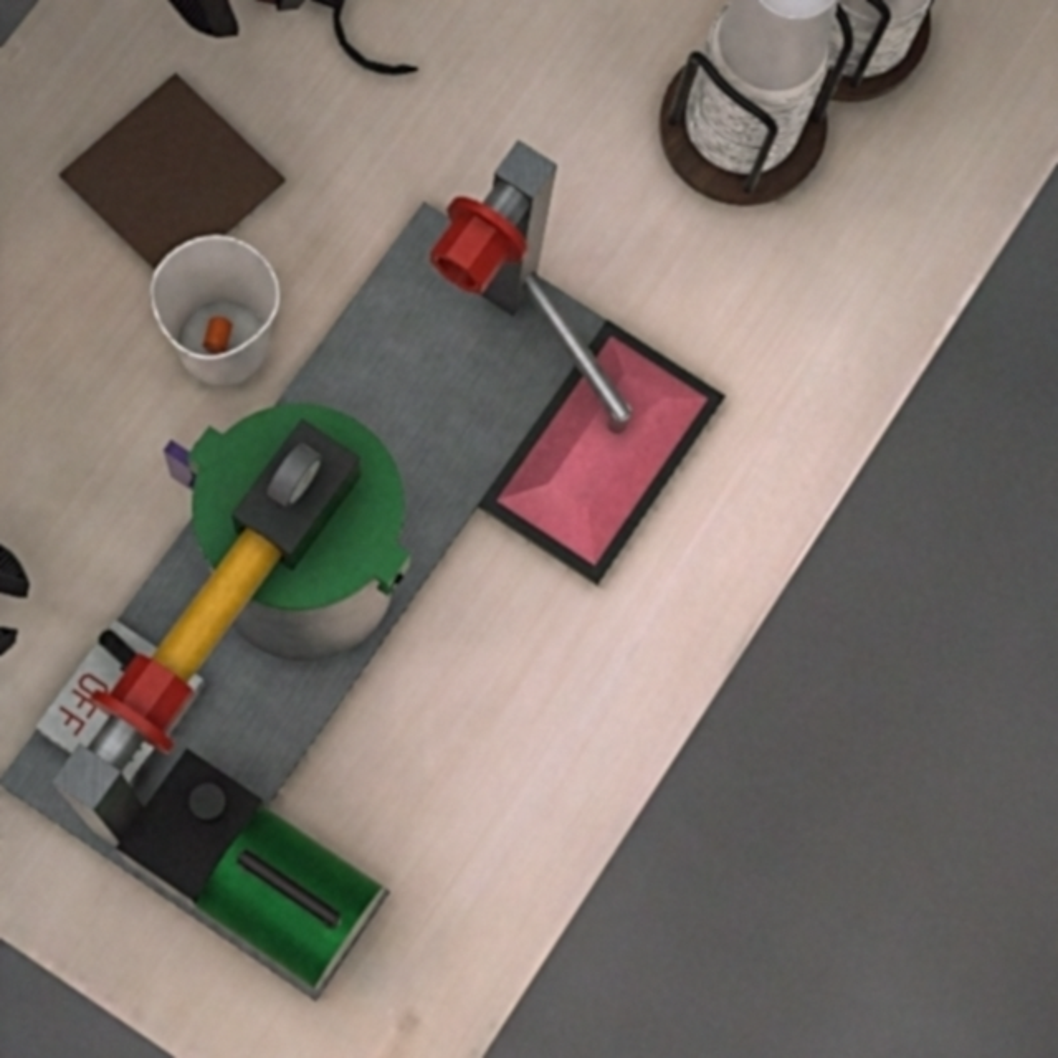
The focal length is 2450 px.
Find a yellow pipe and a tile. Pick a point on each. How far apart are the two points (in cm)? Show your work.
Yellow pipe: at (204, 610), depth: about 126.9 cm
Tile: at (169, 157), depth: about 153.4 cm
Gap across the image: about 28.1 cm
Depth gap = 153.4 - 126.9 = 26.5 cm
Distance = sqrt(gap across the image^2 + depth gap^2) = sqrt(28.1^2 + 26.5^2) = 38.6 cm
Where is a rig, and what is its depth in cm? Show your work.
Position in the image: (151, 754)
Edge pixels: (156, 892), (566, 294)
Size in pixels = sqrt((566 - 156)^2 + (892 - 294)^2) = 725 px
Physical size: about 42.8 cm
Depth = focal length * physical size / size in pixels = 2450 * 42.8 / 725 = 144.6 cm
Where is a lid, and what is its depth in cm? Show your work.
Position in the image: (276, 471)
Edge pixels: (193, 520), (403, 494)
Size in pixels = sqrt((403 - 193)^2 + (520 - 494)^2) = 212 px
Physical size: about 11.3 cm
Depth = focal length * physical size / size in pixels = 2450 * 11.3 / 212 = 130.6 cm
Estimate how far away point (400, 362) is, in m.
1.51
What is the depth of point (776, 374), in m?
1.53
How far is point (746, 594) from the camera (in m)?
1.49
